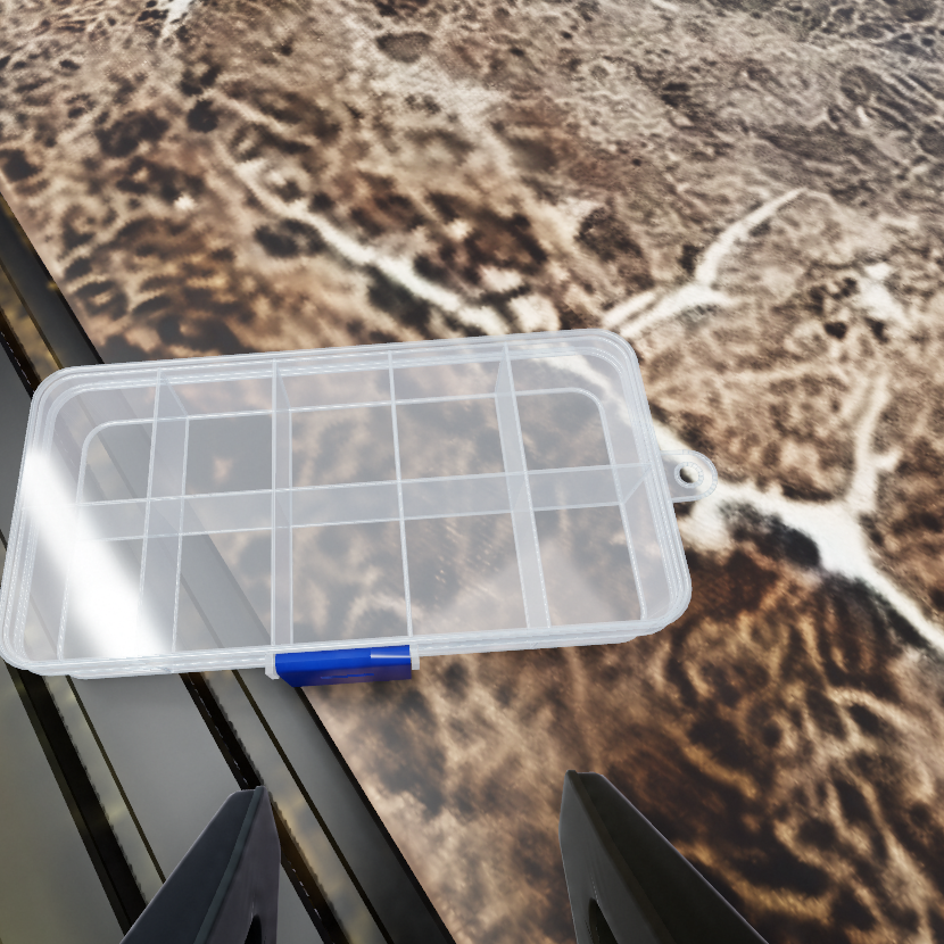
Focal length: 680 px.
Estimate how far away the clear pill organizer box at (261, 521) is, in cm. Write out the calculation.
Physical size ~ 14.0 cm
Edge pixels: (9, 540), (716, 487)
Size in pixels = sqrt((716 - 9)**2 + (540 - 487)**2) = 709 px
Depth = focal length * physical size / size in pixels = 680 * 14.0 / 709 = 13.4 cm
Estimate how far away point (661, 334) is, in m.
0.169
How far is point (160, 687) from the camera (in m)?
0.141
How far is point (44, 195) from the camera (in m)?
0.197
